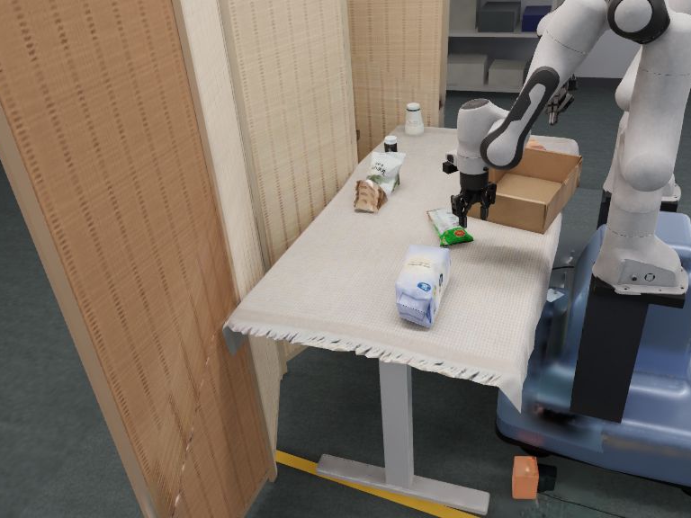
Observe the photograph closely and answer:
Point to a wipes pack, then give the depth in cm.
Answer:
[419, 276], 149.8 cm

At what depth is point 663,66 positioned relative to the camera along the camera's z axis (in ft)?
4.144

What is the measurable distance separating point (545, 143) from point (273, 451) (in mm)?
1505

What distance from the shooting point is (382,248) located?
1818 mm

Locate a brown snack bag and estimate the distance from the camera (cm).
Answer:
(370, 198), 202.5 cm

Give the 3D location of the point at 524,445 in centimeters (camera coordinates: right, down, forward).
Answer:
(57.1, 59.4, 197.3)

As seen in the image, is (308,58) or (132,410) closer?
(132,410)

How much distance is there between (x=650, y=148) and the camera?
1.311 meters

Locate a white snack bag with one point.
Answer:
(381,165)

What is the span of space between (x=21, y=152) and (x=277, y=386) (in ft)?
4.833

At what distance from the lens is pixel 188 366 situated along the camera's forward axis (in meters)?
1.497

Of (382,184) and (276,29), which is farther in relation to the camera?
(382,184)

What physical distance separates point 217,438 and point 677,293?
48.30 inches

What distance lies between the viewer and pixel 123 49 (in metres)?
1.151

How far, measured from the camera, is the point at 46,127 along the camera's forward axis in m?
1.031

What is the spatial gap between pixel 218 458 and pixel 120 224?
78.0 cm

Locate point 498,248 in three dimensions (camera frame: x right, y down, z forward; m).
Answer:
(0.438, -0.029, 1.771)

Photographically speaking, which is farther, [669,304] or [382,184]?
[382,184]

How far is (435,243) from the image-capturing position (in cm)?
182.2

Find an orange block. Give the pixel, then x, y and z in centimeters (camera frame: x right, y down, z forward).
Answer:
(527, 474), at (54.9, 64.9, 186.8)

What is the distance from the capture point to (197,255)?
1.459 m
